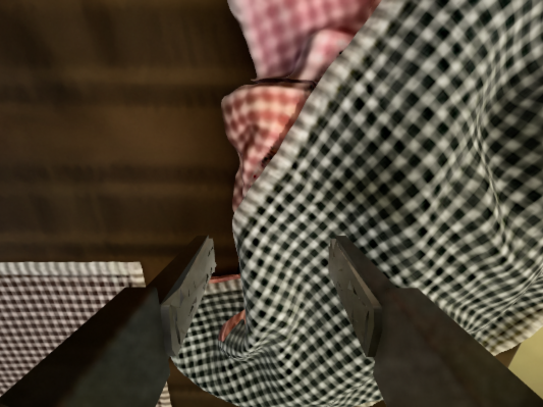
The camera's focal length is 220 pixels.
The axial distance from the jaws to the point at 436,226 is 3 centimeters.
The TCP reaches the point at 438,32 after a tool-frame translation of 8 centimeters right, 9 centimeters up and 4 centimeters forward.
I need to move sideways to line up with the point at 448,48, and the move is 8 centimeters right.
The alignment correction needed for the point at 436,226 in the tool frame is 9 centimeters right and 0 centimeters up.
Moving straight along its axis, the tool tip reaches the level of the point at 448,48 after 3 centimeters.
